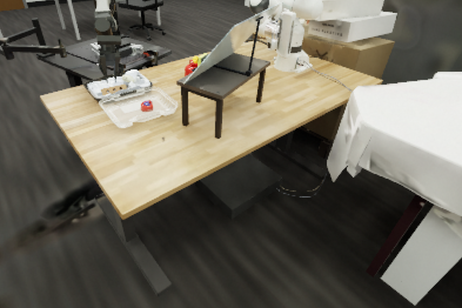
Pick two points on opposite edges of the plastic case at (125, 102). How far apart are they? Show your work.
Physical size ≈ 37.3 cm
Opposite edges: (95, 100), (176, 108)
Apparent size = √((176 − 95)² + (108 − 100)²) = 81 px
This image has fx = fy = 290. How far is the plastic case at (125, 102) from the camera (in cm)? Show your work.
Distance from the camera = focal length × physical size ÷ apparent size = 290 × 37.3 ÷ 81 = 133.5 cm
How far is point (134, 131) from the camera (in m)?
1.17
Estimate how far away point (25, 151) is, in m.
2.21
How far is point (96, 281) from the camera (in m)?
1.41
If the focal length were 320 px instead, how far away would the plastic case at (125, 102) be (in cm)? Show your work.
Distance from the camera = focal length × physical size ÷ apparent size = 320 × 37.3 ÷ 81 = 147.4 cm
